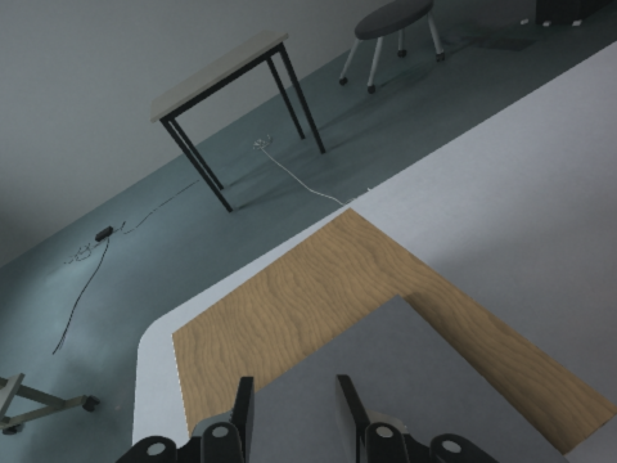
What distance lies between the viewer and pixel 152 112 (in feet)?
5.11

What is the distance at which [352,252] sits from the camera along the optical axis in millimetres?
252

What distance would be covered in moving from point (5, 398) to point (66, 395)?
0.45 m

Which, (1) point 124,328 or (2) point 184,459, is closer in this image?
(2) point 184,459

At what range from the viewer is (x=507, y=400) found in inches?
6.22

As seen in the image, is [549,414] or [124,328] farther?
[124,328]

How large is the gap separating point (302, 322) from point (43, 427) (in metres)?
1.90

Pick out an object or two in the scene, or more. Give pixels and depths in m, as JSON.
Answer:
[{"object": "side table", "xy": [198, 89], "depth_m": 1.486}]

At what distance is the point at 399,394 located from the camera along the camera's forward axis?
0.17 metres

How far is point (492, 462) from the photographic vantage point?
91 mm

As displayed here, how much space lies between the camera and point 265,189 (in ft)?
6.59

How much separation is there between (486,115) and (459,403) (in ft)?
6.17

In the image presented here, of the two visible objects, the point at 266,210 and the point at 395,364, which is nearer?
the point at 395,364

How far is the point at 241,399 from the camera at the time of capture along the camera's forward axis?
0.391 feet

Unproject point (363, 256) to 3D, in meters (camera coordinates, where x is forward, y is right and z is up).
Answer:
(0.246, 0.042, -0.020)

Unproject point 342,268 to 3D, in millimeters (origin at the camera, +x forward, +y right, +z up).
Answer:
(245, 26, -29)

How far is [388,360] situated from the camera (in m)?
0.18

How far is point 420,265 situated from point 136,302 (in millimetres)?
1889
